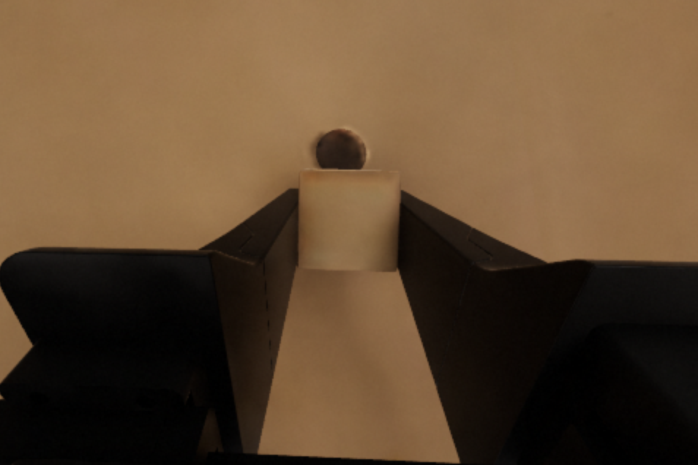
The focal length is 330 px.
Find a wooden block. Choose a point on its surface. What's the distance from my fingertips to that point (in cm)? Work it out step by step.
Where the fingertips would meet: pixel (340, 204), depth: about 11.4 cm
Wooden block: pixel (360, 237), depth: about 9.7 cm
Ahead = object depth - fingertip depth = 9.7 - 11.4 = -1.7 cm
Right of the fingertips: about 0.5 cm
Down from the fingertips: about 0.9 cm
Total distance = sqrt(ahead^2 + right^2 + down^2) = sqrt((-1.7)^2 + 0.5^2 + 0.9^2) = 2.0 cm
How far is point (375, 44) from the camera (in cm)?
13.9
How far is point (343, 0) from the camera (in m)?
0.138
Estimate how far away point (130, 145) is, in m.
0.145
